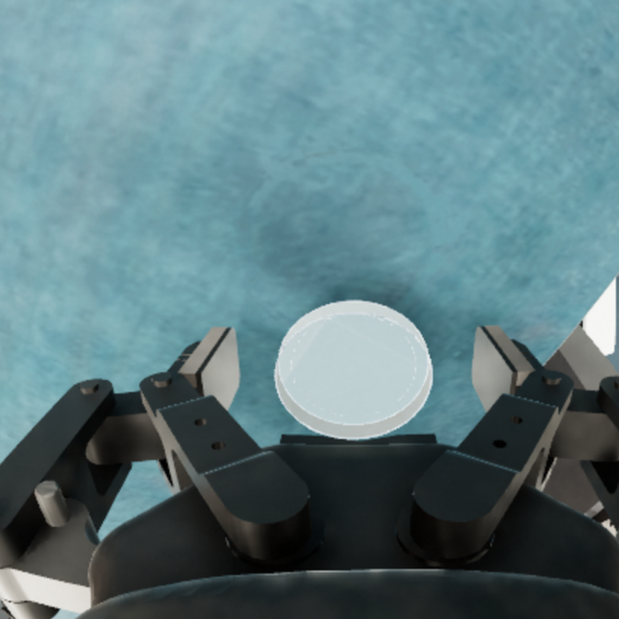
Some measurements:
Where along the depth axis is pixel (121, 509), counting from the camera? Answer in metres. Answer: 0.245 metres, roughly.
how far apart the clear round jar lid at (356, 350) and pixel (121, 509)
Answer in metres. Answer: Best guess: 0.180 metres.
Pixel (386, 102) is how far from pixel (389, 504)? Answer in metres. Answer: 0.119 metres
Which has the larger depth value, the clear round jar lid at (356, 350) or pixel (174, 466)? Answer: The clear round jar lid at (356, 350) lies farther out.
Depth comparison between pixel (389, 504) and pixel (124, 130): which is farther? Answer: Probably pixel (124, 130).
